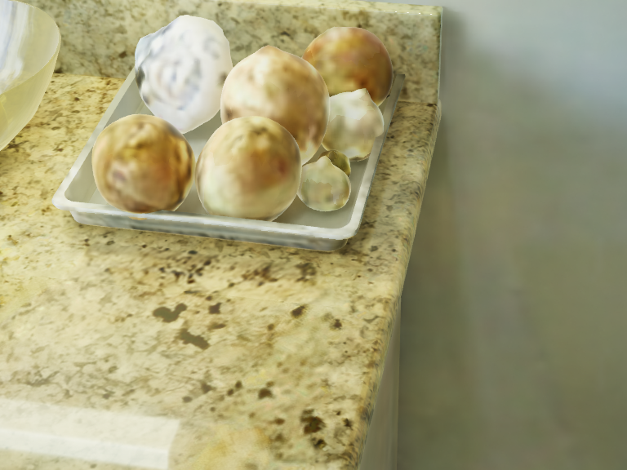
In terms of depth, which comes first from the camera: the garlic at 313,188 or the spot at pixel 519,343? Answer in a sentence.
It looks like the garlic at 313,188 is nearer.
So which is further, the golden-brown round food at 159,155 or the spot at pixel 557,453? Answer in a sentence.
It would be the spot at pixel 557,453.
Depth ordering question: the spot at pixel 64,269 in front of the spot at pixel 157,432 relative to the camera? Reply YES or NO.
NO.
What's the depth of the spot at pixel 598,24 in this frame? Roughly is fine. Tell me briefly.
Around 1.26 metres.
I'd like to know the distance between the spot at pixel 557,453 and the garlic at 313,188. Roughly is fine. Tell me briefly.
Best guess: 0.62 metres.
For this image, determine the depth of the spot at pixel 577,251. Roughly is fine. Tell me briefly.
Maybe 1.42 metres.
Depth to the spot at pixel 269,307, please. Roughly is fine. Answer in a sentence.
It's roughly 1.06 metres from the lens.
